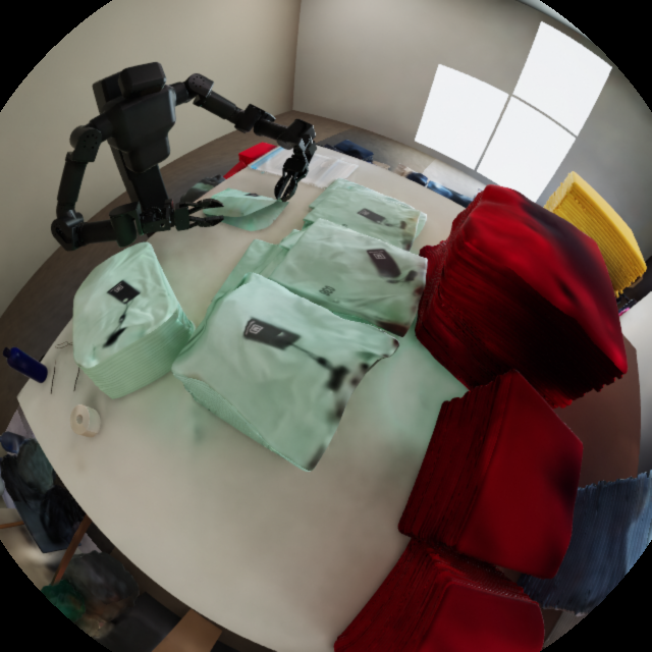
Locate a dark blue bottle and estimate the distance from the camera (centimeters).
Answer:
(31,366), 45.8 centimeters

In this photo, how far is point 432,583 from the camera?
27.9cm

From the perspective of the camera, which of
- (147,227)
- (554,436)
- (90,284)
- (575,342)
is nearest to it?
(575,342)

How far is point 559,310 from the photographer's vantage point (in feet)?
1.071

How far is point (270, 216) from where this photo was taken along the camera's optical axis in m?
0.919

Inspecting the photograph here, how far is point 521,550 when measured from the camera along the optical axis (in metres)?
0.275

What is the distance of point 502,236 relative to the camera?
1.277ft

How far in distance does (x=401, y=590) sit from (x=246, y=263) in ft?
3.090

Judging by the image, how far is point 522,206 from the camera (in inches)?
17.79

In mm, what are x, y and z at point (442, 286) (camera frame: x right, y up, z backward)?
(220, 74, -470)

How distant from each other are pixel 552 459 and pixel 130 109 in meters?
1.480

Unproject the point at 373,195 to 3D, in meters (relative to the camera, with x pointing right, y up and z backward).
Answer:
(0.193, 0.535, -0.998)

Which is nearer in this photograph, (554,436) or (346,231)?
(554,436)

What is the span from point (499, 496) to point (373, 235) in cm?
77.3

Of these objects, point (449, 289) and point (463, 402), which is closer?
point (449, 289)

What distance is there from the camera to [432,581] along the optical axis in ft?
0.926

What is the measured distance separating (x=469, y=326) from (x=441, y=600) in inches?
19.79

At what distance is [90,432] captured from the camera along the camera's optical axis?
0.471 m
